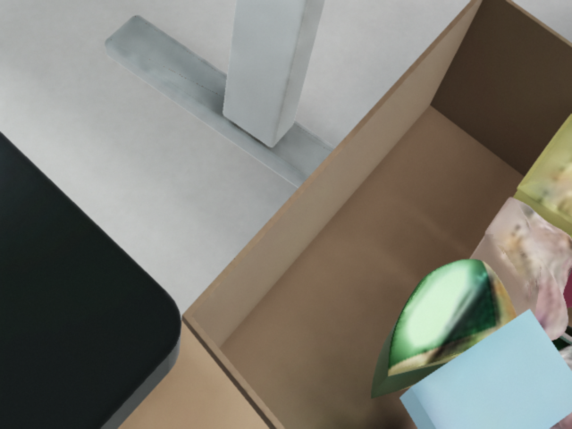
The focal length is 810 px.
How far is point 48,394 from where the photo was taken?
1.317 feet

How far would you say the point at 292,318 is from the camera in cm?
70.3

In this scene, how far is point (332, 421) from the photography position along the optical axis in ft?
2.187

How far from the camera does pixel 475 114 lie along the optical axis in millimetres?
794

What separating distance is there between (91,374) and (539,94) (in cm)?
48.7

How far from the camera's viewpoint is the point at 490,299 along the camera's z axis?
1.972 feet

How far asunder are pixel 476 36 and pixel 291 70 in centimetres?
22.6

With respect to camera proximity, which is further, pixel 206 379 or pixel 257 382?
pixel 257 382

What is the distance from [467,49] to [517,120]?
0.082 m

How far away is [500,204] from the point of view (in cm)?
78.7

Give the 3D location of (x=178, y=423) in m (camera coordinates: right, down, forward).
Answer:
(-0.064, 0.124, 0.482)

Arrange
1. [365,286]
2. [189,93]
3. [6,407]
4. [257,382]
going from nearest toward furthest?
[6,407] < [257,382] < [365,286] < [189,93]

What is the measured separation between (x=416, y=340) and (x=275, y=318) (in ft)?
0.521

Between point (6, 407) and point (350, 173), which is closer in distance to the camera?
point (6, 407)

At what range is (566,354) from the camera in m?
0.596

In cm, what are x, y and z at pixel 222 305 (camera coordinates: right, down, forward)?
(-4.5, 6.4, 57.6)

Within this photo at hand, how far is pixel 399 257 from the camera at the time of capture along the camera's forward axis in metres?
0.745

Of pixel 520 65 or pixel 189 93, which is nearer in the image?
pixel 520 65

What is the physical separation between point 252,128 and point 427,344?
494 millimetres

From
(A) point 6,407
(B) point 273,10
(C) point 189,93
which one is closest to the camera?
(A) point 6,407

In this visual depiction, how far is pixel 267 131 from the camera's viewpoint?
99.2 cm

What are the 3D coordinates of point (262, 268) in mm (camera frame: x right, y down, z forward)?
(-18, 41, 618)

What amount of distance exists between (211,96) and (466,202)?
0.400m
